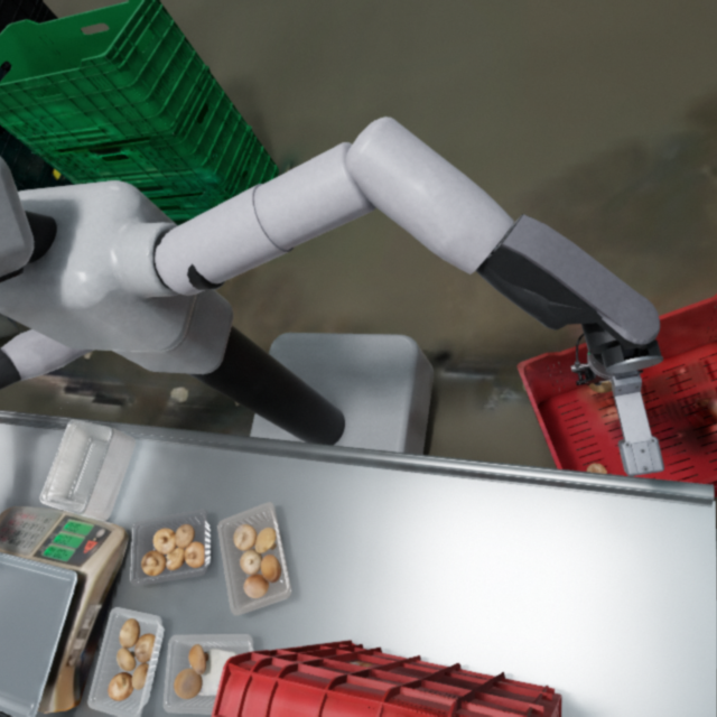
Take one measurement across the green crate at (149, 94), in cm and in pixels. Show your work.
Actual size ≈ 40.3 cm
Edge pixels: (67, 16), (90, 144)
Size in pixels = √((90 − 67)² + (144 − 16)²) = 130 px
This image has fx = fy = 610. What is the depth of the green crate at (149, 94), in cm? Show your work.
Depth = focal length × actual size ÷ size in pixels = 610 × 40.3 ÷ 130 = 189.1 cm
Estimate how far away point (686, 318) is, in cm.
148.8
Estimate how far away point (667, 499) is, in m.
0.905
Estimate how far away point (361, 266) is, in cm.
219.9
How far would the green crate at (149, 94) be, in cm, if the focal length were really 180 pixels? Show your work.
Depth = focal length × actual size ÷ size in pixels = 180 × 40.3 ÷ 130 = 55.8 cm
